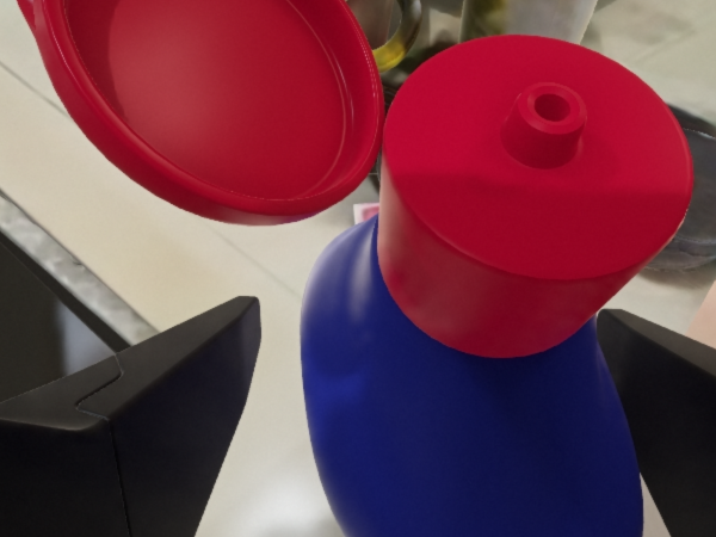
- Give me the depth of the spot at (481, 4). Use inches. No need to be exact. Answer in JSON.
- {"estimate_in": 12}
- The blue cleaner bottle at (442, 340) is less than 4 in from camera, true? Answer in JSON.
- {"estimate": true}
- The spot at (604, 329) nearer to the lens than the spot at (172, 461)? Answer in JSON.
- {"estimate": false}
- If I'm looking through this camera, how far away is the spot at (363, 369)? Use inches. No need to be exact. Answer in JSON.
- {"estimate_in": 3}
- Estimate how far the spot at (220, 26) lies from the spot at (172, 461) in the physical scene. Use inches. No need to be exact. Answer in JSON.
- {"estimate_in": 2}
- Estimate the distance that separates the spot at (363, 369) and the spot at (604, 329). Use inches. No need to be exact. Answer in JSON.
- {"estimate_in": 2}
